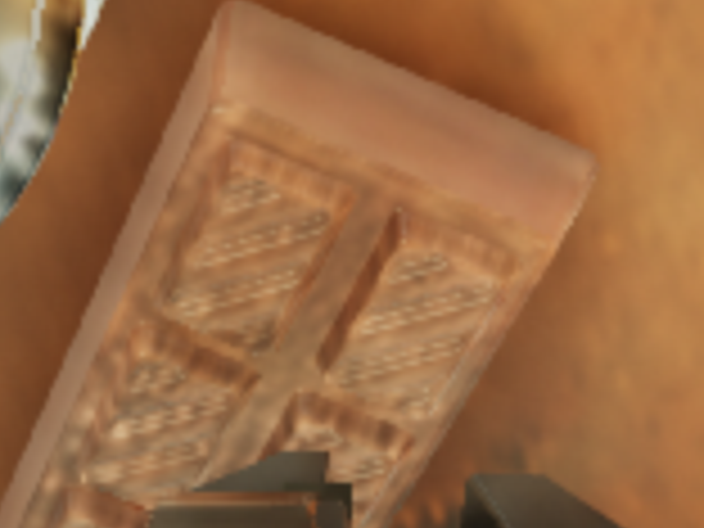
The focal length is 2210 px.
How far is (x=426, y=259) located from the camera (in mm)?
164

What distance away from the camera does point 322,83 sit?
0.17 metres

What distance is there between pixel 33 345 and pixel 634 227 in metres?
0.05

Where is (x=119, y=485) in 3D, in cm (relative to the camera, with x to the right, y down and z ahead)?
(-1.9, 1.8, 18.3)

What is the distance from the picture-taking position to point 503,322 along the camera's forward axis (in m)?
0.17

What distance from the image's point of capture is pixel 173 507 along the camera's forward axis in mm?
129

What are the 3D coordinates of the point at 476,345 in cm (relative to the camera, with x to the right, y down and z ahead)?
(1.0, 0.6, 17.1)

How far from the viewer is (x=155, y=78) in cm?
17.5

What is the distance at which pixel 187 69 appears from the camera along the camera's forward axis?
174 millimetres

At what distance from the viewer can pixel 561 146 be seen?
170mm

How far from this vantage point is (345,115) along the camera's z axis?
0.538ft

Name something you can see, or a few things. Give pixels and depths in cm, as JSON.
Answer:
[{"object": "chocolate bar", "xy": [300, 160], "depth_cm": 16.3}]
